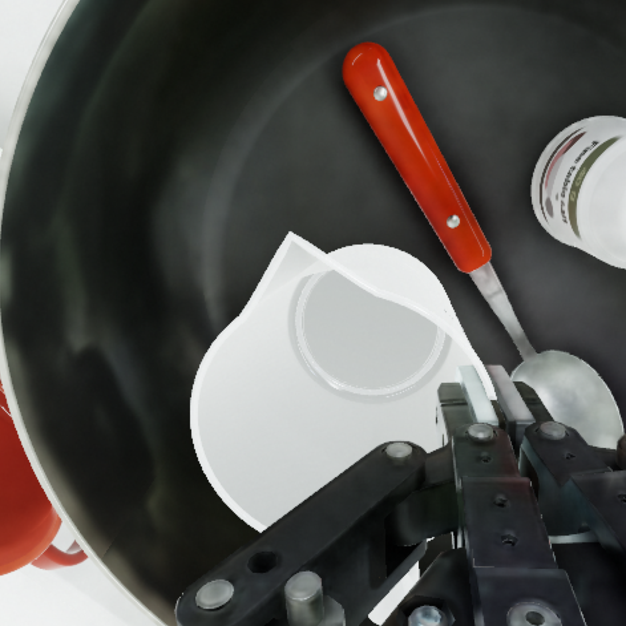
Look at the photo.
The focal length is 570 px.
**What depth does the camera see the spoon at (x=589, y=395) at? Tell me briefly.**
Roughly 224 mm from the viewpoint.

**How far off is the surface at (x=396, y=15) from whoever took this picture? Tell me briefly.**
About 202 mm.

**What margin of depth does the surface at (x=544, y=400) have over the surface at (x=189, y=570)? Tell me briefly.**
That's about 46 mm.

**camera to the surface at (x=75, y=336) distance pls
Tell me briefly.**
I'd say 174 mm.

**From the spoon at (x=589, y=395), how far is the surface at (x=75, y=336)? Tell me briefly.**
The distance is about 191 mm.

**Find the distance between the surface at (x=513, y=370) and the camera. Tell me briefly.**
Depth: 235 mm.

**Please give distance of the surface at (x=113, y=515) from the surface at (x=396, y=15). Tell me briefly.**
About 186 mm.

